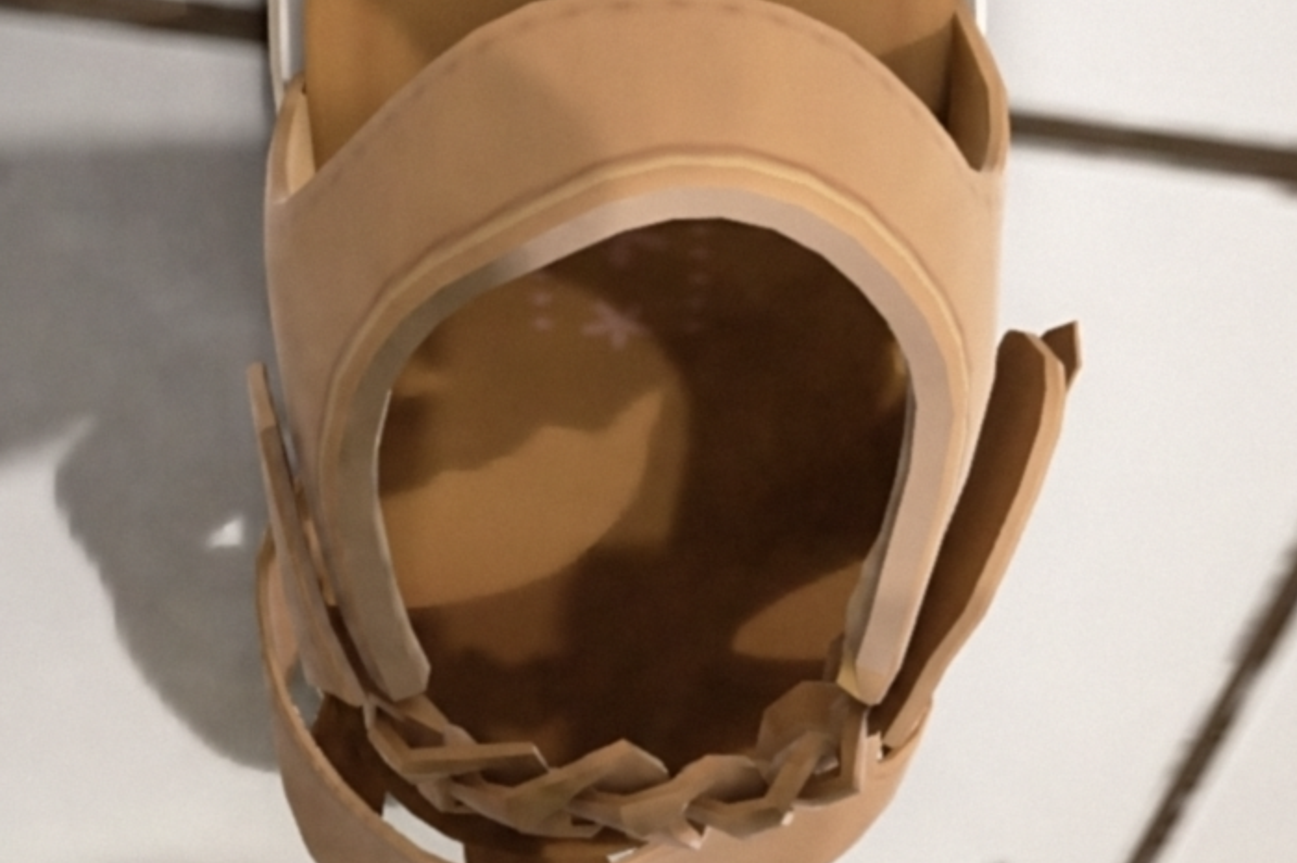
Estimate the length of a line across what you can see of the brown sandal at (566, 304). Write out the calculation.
Physical size ~ 5.1 cm
Edge pixels: (270, 304), (1000, 304)
Apparent size = 1000 - 270 = 730 px
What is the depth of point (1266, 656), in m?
0.27
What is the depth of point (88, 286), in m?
0.23
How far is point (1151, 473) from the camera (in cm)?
24.5
